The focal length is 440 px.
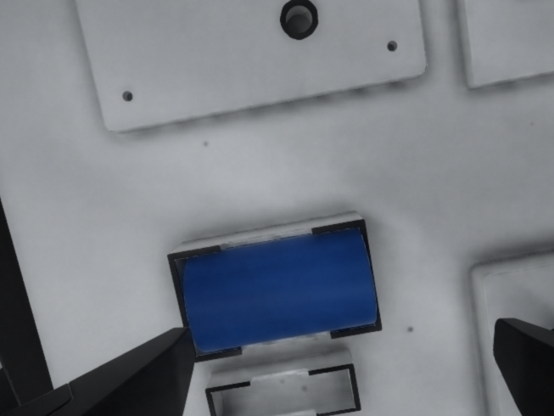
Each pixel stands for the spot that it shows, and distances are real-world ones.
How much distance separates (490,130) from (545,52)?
0.029 meters

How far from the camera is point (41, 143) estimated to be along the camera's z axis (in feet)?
0.539

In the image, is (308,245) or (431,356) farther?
(431,356)

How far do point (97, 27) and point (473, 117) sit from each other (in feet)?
0.435

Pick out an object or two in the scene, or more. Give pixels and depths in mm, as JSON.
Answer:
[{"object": "large blue cylinder", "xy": [249, 300], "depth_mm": 134}]

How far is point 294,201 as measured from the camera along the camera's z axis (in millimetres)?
163

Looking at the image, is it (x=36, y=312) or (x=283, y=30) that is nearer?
(x=283, y=30)

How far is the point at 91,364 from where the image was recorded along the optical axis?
6.83 inches

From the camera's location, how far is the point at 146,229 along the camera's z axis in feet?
0.547

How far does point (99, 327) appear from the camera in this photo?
0.563 ft

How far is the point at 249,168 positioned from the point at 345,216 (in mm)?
39

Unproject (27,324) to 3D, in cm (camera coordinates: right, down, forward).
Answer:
(-9.9, 4.7, 17.9)

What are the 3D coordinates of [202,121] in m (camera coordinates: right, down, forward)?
(-0.027, -0.031, 0.161)

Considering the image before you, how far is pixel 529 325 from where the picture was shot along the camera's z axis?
96 millimetres

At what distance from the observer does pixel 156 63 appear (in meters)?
0.151

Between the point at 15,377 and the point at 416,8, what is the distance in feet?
0.675

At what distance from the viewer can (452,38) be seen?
15.5 centimetres
